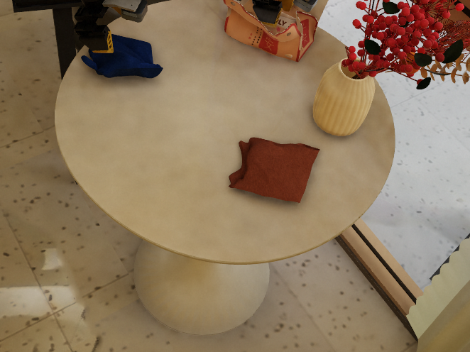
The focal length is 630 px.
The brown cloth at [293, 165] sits 118 cm from the camera.
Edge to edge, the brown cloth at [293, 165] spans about 13 cm.
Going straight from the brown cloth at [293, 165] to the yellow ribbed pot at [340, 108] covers 15 cm.
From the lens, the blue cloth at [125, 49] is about 133 cm away.
